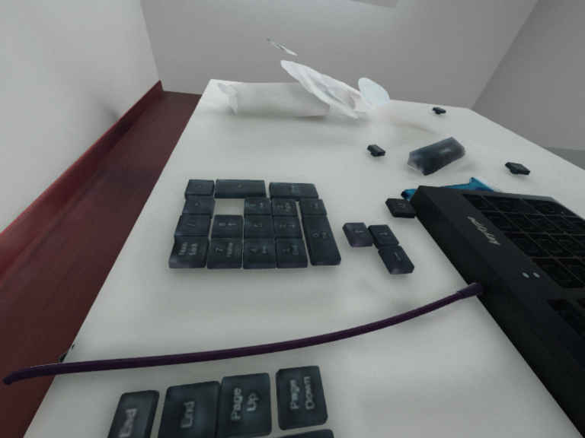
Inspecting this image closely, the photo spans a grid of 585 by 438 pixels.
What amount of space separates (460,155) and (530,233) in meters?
0.133

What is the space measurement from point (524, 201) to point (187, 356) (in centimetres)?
24.2

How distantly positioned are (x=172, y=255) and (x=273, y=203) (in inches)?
2.48

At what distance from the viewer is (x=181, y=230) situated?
0.120m

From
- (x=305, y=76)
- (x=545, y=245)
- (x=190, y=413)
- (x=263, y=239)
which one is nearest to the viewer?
(x=190, y=413)

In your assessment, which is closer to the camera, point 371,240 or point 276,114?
point 371,240

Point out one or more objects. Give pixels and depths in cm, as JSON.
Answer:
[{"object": "purple keyboard cord", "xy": [91, 366], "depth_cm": 7.7}, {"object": "number pad keycap", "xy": [264, 249], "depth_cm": 11.9}, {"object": "navigation keycap", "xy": [295, 391], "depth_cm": 7.7}, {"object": "white crumpled bag", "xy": [311, 80], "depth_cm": 25.9}]

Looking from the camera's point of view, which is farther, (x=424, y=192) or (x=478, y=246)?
(x=424, y=192)

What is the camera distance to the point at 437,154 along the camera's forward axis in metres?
0.228

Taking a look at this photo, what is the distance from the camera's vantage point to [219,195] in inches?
5.76

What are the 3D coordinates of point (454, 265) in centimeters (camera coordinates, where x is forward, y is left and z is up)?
(13.7, -9.4, -2.7)

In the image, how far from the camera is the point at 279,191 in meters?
0.156

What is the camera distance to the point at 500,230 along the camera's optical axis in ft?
0.490

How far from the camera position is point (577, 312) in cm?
10.6

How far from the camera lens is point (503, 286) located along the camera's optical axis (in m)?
0.111

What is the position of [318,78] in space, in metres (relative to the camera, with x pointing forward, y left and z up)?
(0.268, -0.030, 0.159)

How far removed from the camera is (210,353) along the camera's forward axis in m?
0.085

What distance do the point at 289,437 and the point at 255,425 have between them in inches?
0.41
